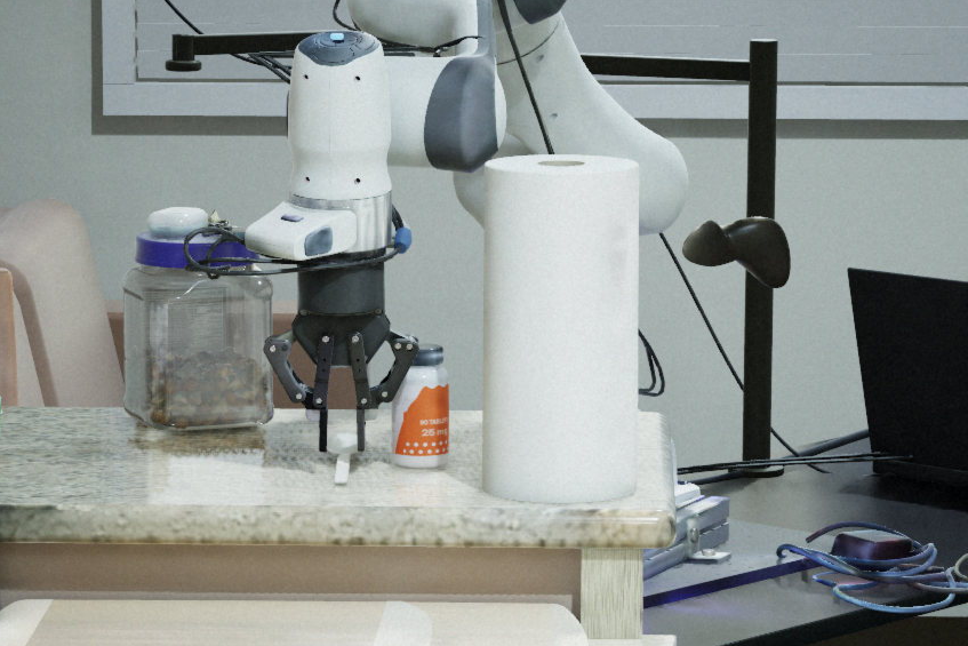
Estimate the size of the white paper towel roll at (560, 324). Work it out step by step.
Physical span ≈ 29.7 cm
Endpoints: (559, 502), (561, 154)
Span in the image = √((561 − 559)² + (502 − 154)²) = 348 px
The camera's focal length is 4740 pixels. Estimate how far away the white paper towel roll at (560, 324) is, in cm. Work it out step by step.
Distance from the camera = focal length × physical span ÷ span in the image = 4740 × 29.7 ÷ 348 = 404.5 cm
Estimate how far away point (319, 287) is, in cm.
404.0
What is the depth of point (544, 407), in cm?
396.9
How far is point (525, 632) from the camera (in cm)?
388.4
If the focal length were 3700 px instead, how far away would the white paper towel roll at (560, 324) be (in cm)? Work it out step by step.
Distance from the camera = focal length × physical span ÷ span in the image = 3700 × 29.7 ÷ 348 = 315.8 cm
